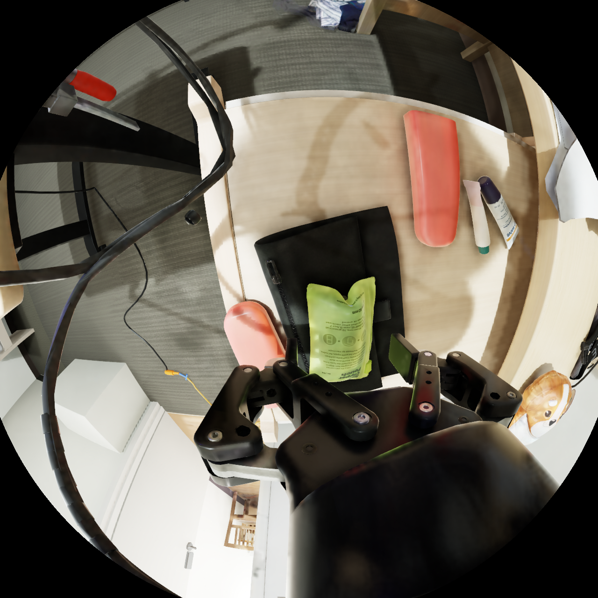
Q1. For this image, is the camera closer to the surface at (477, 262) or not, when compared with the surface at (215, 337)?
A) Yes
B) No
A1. A) Yes

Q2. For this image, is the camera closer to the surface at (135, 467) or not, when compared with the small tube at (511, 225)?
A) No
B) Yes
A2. A) No

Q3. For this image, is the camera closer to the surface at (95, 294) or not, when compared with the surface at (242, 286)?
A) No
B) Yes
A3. A) No

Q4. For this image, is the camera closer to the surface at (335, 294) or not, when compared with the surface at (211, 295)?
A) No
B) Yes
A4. B) Yes

